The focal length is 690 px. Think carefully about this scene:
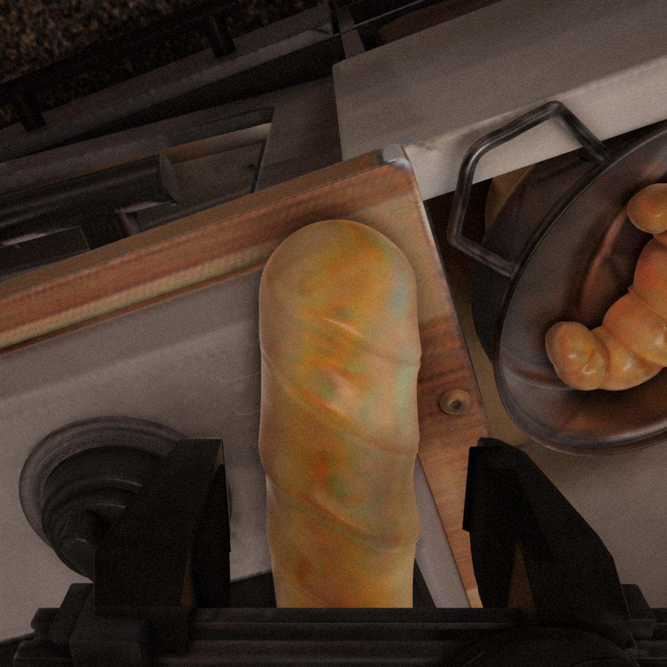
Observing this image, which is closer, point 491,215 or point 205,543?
point 205,543

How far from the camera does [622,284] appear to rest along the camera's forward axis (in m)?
0.204

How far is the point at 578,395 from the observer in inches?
8.39

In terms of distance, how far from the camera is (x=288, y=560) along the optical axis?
0.140m

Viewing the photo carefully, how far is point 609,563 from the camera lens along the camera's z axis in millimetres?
102

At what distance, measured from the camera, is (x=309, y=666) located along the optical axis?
0.323 feet

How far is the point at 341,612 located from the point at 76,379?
77 mm

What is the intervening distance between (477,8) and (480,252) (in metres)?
0.277

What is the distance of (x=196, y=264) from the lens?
148 mm

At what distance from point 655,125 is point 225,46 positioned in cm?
40.1

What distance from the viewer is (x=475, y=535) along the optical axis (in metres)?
0.134

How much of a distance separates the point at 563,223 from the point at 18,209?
154 mm

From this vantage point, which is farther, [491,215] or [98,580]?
[491,215]

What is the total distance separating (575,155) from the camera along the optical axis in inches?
6.28

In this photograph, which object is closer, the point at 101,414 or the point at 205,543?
the point at 205,543

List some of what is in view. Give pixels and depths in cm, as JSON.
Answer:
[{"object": "bread", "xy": [364, 533], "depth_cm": 13.3}]

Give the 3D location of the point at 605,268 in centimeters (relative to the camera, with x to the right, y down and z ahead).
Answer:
(7.8, -1.9, 19.9)

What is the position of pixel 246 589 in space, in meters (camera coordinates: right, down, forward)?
(-0.022, 0.066, 0.177)
